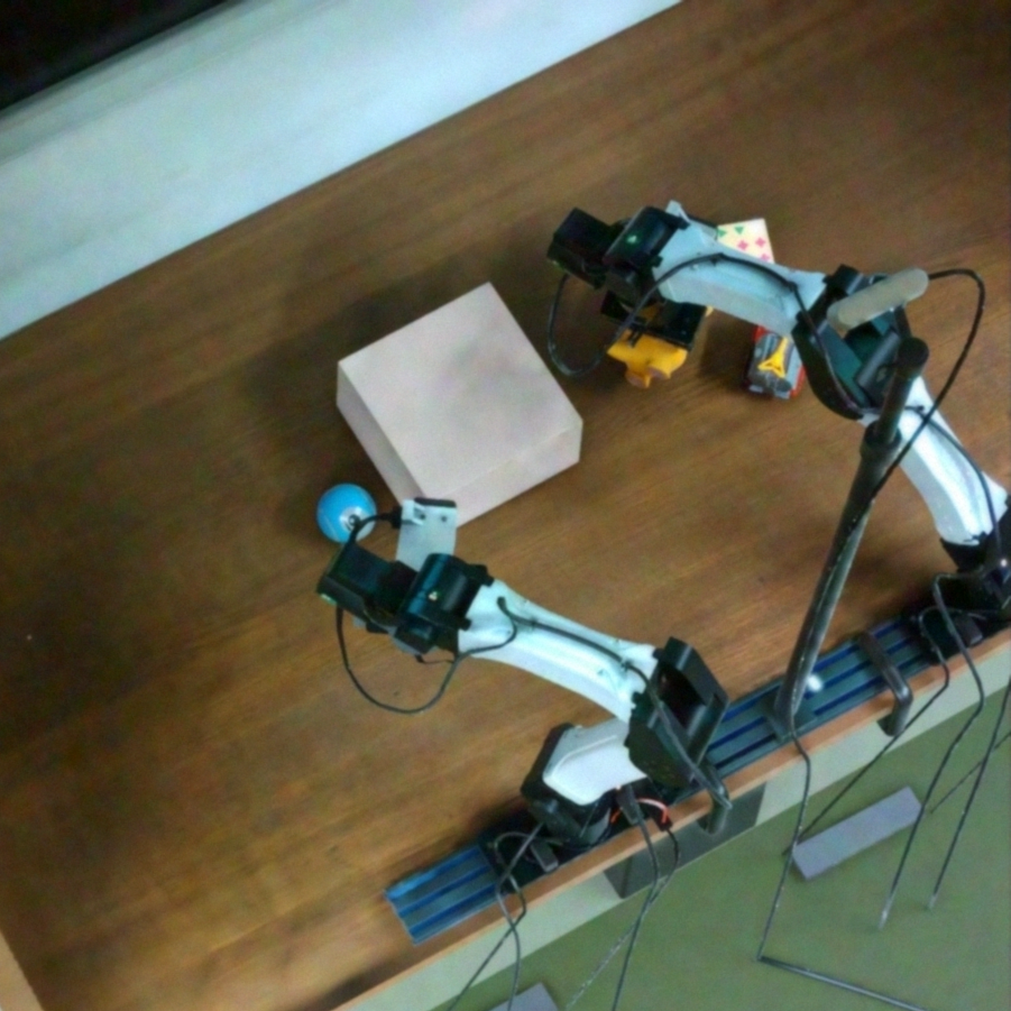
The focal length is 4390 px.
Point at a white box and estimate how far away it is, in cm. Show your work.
Pixel: (477, 449)
Endpoints: (410, 323), (507, 500)
Size in the image = sqrt((507 - 410)^2 + (500 - 323)^2) = 202 px
True size: about 20.9 cm
Distance from the camera = focal length * true size / size in the image = 4390 * 20.9 / 202 = 454.2 cm
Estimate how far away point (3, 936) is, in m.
4.378
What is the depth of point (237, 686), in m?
4.482
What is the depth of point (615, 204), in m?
4.698
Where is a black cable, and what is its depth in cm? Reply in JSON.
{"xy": [973, 334], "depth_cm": 373.1}
